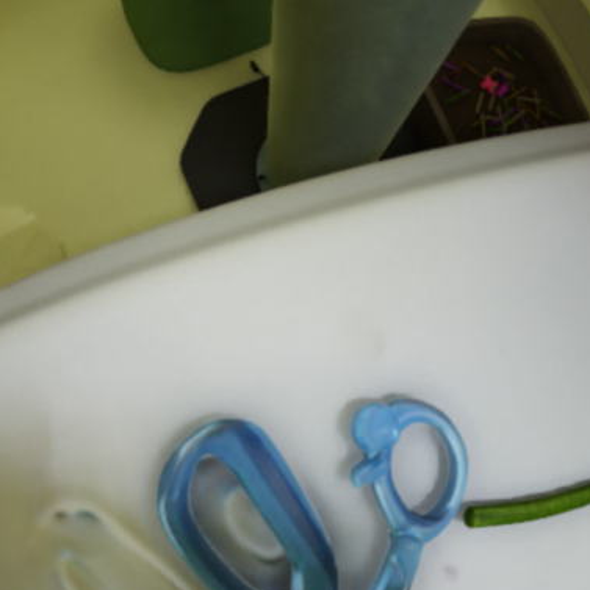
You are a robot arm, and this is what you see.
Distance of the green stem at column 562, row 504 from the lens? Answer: roughly 13.3 centimetres
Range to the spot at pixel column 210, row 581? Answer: roughly 12.0 centimetres
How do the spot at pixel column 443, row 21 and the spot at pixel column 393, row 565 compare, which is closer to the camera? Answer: the spot at pixel column 393, row 565
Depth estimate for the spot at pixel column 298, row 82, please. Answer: roughly 43.6 centimetres
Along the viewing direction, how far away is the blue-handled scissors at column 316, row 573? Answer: roughly 12.1 centimetres
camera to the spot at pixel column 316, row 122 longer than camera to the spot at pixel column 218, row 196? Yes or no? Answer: no
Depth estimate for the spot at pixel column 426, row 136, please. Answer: roughly 85.4 centimetres
